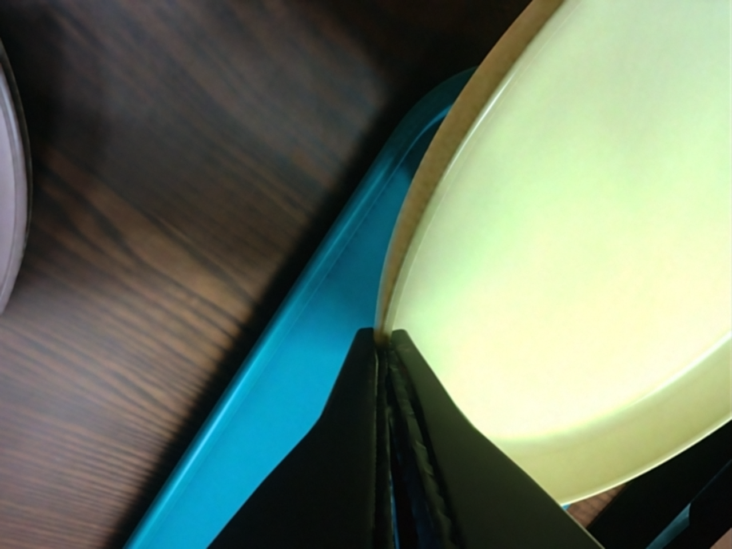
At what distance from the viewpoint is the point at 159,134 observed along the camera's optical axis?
0.14m

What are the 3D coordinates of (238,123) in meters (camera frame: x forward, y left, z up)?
(0.146, 0.039, 0.047)

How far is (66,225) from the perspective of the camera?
140 millimetres

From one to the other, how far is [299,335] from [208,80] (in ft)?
0.33

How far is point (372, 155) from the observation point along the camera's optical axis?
17.0cm

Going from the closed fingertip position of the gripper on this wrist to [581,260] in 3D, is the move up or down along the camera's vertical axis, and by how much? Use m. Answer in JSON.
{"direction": "up", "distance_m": 0.020}

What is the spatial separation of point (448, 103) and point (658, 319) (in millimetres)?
99

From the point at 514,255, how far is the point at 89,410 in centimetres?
15.9

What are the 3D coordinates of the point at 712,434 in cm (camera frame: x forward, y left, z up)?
(40.1, -29.5, -13.6)

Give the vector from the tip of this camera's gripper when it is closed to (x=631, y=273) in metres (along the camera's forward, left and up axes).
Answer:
(0.036, -0.073, 0.017)

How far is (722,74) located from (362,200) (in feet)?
0.32

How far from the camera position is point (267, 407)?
0.20 meters

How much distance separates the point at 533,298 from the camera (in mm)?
126

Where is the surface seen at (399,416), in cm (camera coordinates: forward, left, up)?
(6.7, -0.5, -2.0)

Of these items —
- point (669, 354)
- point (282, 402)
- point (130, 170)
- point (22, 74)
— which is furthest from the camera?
point (282, 402)

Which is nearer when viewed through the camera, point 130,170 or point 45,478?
point 130,170

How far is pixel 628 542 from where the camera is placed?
0.42 m

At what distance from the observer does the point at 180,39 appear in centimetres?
12.9

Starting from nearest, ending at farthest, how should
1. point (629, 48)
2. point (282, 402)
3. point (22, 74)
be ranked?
1. point (629, 48)
2. point (22, 74)
3. point (282, 402)

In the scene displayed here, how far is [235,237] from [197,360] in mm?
53

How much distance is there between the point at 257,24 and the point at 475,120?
9.6 centimetres

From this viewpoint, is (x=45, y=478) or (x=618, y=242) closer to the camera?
(x=618, y=242)

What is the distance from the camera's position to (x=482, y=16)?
16.1 centimetres

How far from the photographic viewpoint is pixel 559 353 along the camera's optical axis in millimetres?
145

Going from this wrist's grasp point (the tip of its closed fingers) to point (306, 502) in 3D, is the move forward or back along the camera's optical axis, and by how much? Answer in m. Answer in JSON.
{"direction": "back", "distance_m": 0.052}

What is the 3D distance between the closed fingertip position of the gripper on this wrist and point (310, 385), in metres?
0.12

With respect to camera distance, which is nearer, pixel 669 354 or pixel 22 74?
pixel 22 74
